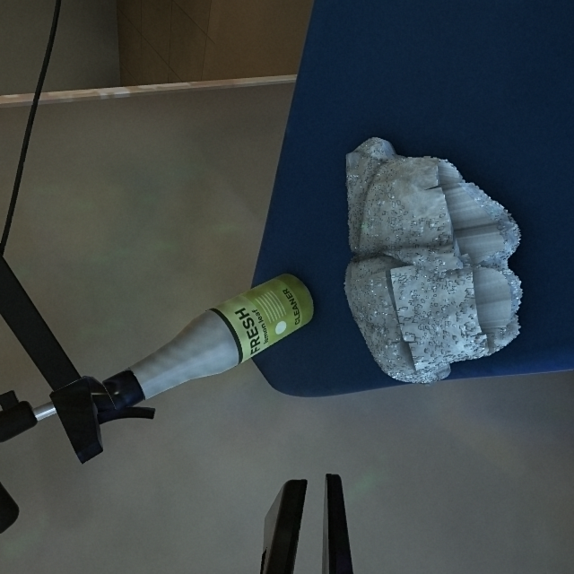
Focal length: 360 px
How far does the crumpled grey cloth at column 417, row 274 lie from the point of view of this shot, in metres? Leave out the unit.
0.214
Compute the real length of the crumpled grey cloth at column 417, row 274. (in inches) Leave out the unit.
6.1
